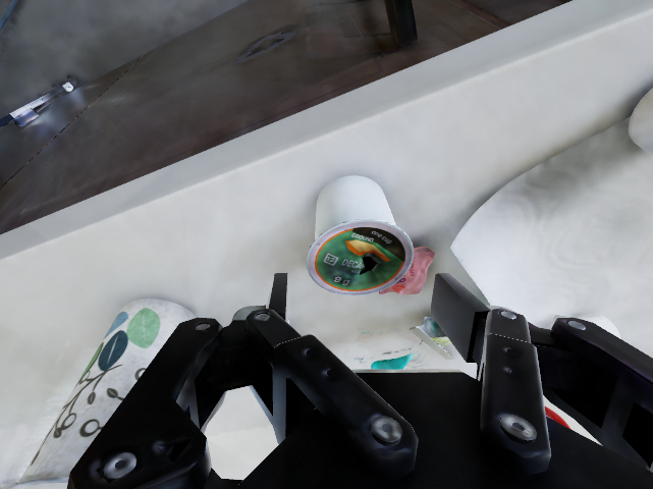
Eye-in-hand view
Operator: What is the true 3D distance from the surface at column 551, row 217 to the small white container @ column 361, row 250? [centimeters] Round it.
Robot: 13 cm
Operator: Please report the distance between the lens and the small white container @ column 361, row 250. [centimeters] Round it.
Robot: 16 cm
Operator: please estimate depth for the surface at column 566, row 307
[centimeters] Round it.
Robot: 28 cm
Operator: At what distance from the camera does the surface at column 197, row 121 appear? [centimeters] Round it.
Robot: 29 cm
